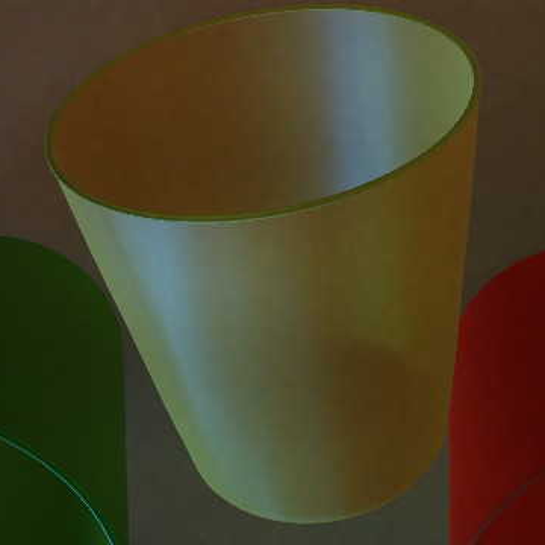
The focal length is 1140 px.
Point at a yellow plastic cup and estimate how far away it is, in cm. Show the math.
Pixel: (261, 185)
Opposite edges: (229, 502), (272, 7)
Apparent size = √((272 − 229)² + (502 − 7)²) = 497 px
True size ≈ 10.1 cm
Depth = focal length × true size ÷ apparent size = 1140 × 10.1 ÷ 497 = 23.2 cm
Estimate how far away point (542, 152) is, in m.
0.25
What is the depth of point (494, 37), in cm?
23.5
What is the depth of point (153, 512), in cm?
29.8
